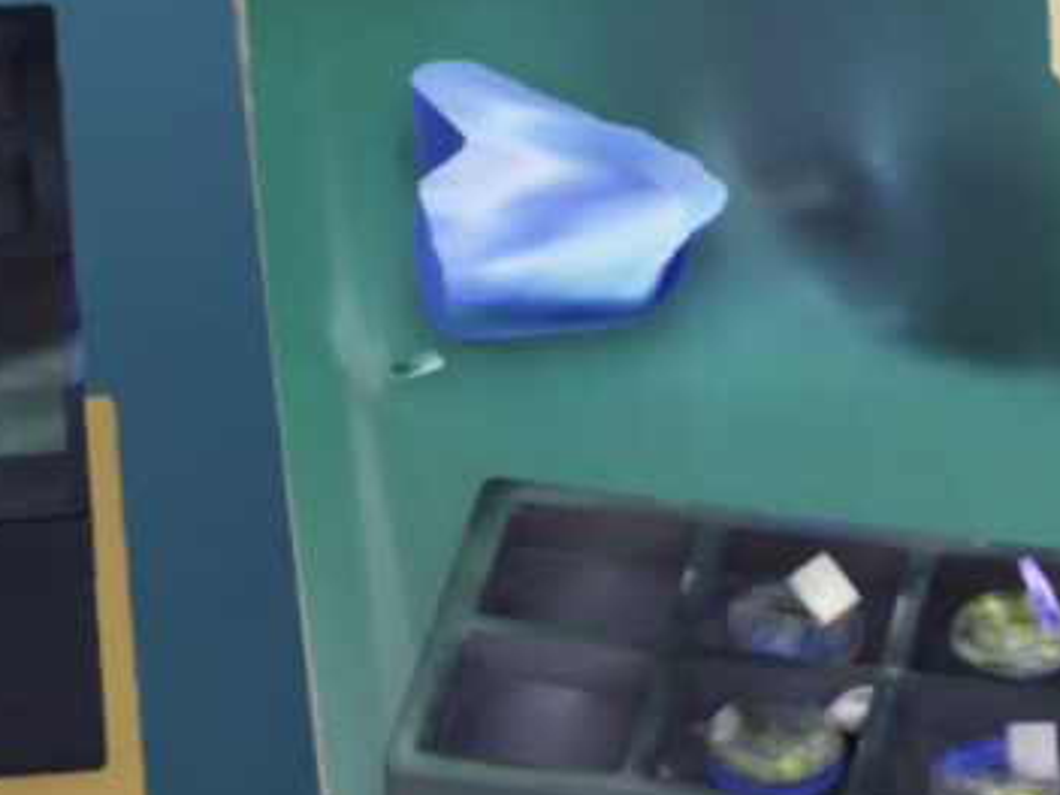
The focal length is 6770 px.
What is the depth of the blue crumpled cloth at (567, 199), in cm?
227.1
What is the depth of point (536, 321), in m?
2.203
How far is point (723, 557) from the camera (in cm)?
209.4
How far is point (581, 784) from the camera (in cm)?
198.9
